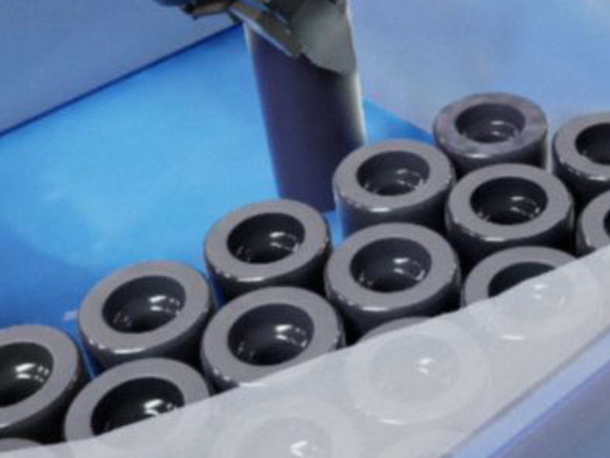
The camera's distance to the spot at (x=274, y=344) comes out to 428 millimeters.
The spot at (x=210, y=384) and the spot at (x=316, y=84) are 193 millimeters apart.
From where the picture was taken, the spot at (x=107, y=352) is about 418 millimeters away.
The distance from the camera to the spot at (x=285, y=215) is 465 millimeters.
